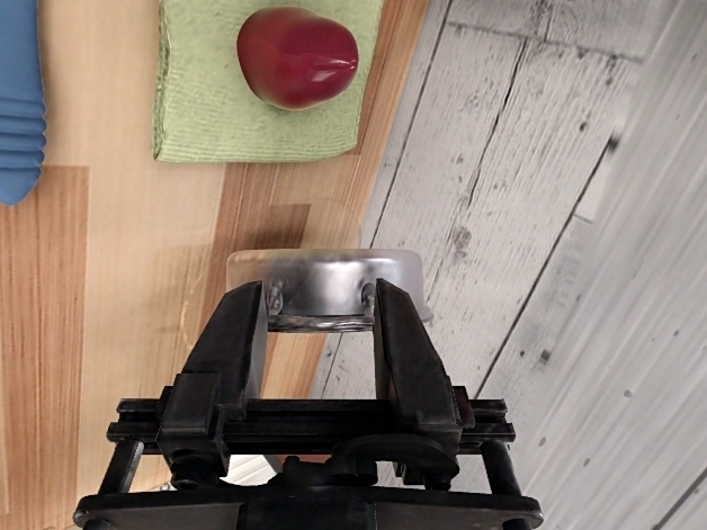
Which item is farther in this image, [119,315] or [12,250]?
[119,315]

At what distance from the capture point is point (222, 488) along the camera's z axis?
0.307ft

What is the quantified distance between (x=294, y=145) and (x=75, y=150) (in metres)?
0.094

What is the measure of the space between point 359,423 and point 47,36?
15.5 cm

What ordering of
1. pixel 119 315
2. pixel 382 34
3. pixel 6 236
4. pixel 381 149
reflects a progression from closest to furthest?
pixel 6 236, pixel 119 315, pixel 382 34, pixel 381 149

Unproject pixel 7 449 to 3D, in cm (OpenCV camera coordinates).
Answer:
(-16.2, 8.6, 20.3)

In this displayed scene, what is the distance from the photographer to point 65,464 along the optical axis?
0.756 feet

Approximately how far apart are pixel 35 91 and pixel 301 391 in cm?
27.4

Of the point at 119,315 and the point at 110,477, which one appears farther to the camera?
the point at 119,315

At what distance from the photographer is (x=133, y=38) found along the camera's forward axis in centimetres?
15.6

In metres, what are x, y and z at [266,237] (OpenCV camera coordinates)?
(-0.049, -0.015, 0.248)

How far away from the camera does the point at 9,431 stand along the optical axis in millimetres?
199

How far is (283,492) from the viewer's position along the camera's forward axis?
0.306ft

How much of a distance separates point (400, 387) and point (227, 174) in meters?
0.144

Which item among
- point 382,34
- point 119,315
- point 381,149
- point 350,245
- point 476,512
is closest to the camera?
point 476,512

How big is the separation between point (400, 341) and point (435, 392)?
0.017 meters

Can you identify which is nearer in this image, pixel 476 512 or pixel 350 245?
pixel 476 512

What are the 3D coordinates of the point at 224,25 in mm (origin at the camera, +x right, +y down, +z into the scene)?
(-50, -93, 168)

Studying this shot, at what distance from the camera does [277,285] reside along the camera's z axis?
16.5 centimetres

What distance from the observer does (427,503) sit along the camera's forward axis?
0.094 metres

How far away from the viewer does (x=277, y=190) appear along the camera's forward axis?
0.237 metres

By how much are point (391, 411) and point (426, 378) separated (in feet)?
0.043

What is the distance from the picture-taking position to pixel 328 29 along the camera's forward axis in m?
0.165
